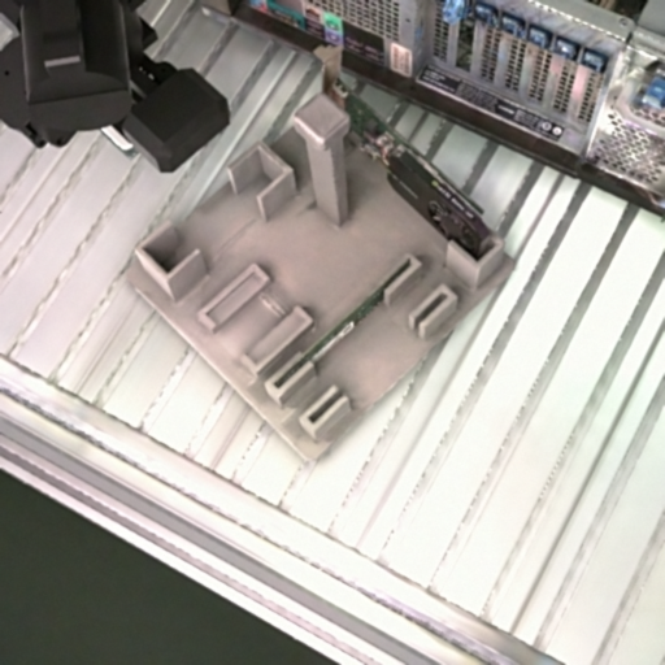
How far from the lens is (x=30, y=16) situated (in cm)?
63.9

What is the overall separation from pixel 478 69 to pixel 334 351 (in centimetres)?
24.7

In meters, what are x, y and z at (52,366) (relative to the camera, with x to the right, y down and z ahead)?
(-0.210, 0.026, 0.871)

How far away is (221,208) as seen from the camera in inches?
35.49

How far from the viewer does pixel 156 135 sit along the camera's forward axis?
0.730m

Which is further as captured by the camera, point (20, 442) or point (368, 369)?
point (20, 442)

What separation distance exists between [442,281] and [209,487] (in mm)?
231

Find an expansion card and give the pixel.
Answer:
(388, 146)

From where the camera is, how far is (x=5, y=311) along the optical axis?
2.915 feet

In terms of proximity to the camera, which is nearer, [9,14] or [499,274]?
[9,14]

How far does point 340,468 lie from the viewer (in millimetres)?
835

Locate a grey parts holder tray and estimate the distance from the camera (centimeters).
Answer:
[239,244], 89.0 centimeters

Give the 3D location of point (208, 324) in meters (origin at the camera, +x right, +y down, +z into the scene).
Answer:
(-0.091, -0.006, 0.855)

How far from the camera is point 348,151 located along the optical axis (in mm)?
915

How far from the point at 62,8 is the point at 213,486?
1.181 feet

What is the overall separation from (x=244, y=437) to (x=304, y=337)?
0.283 ft

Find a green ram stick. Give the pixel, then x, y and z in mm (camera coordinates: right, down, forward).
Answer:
(311, 353), at (-15, 15, 833)

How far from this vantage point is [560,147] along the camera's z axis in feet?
2.928

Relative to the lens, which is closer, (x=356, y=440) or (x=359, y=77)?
(x=356, y=440)

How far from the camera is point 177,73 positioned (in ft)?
2.444
